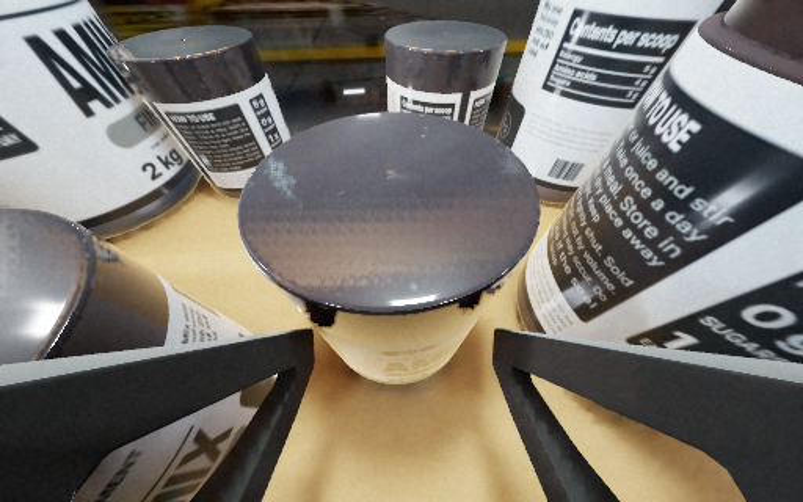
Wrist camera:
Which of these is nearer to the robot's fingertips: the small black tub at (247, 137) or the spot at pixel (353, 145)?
the spot at pixel (353, 145)
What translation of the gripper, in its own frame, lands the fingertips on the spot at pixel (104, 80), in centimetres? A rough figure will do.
left 21cm, up 14cm, forward 10cm
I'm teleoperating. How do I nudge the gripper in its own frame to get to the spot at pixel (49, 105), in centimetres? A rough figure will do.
left 22cm, up 11cm, forward 8cm
